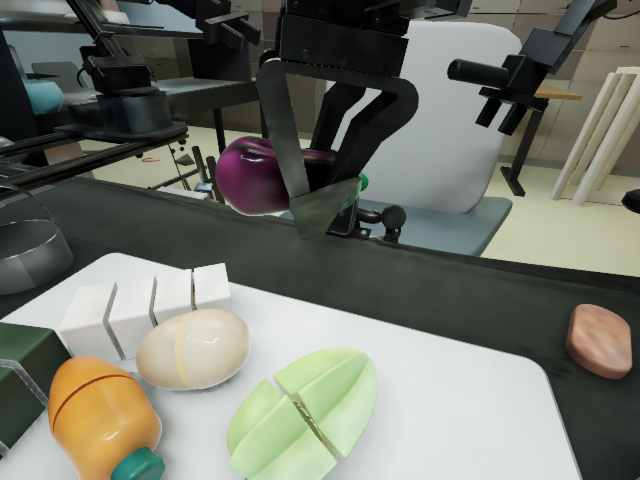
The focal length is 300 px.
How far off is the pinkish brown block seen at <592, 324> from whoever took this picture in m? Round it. Approx. 0.22 m.
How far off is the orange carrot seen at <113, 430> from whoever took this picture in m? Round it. Approx. 0.13 m.
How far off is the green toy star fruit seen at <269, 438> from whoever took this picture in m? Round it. Approx. 0.12 m.
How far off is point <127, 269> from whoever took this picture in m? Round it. Approx. 0.27 m.
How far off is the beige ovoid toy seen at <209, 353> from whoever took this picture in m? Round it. Approx. 0.15 m.
